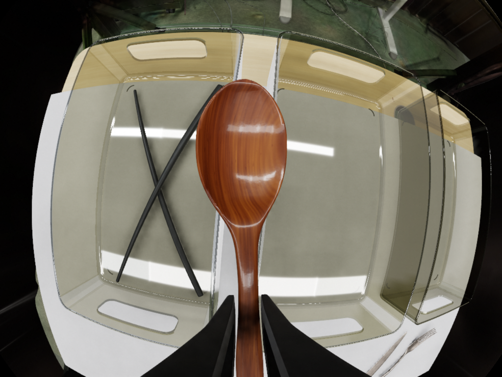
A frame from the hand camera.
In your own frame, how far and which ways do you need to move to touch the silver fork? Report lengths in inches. Approximately 11.5 inches right, 10.0 inches down and 1.9 inches forward.
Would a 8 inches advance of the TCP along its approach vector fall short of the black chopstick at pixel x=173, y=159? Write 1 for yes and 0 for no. 0
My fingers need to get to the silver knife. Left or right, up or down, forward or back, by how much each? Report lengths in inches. About 8.2 inches right, 10.2 inches down and 1.8 inches forward.
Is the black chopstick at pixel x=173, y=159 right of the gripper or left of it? Left.
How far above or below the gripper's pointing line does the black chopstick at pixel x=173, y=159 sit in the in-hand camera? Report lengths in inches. The black chopstick at pixel x=173, y=159 is 2.5 inches up.
